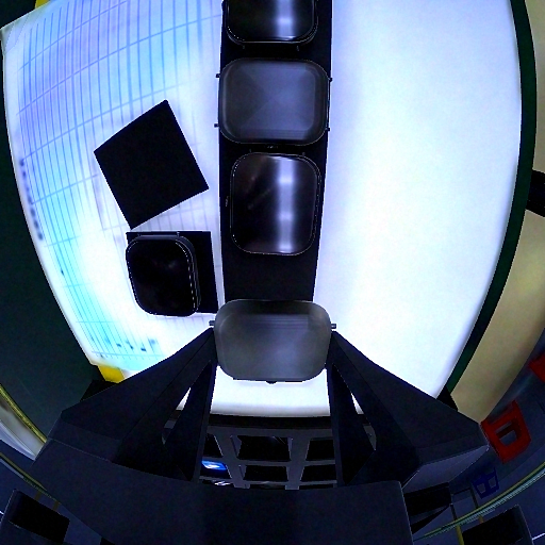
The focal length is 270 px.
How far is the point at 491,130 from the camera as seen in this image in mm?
106

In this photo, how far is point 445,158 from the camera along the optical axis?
11.8 centimetres

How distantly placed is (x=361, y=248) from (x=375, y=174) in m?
0.04

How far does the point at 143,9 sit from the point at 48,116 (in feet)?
0.28

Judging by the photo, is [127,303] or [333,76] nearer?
[333,76]

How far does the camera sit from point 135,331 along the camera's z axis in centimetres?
17.7

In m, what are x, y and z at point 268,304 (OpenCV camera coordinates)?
(-0.001, 0.013, 0.104)

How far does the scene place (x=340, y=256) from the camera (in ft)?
0.48

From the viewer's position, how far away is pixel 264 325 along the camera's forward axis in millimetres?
100

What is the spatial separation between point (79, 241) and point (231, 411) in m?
0.19

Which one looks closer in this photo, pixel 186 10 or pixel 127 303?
pixel 186 10

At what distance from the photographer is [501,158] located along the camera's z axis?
112 mm

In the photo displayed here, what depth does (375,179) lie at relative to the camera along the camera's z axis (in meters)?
0.13

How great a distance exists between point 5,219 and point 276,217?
0.27m

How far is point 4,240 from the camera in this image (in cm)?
18.1

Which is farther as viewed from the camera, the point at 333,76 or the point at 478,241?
the point at 478,241

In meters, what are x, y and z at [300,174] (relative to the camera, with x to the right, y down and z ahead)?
(0.012, -0.043, 0.112)
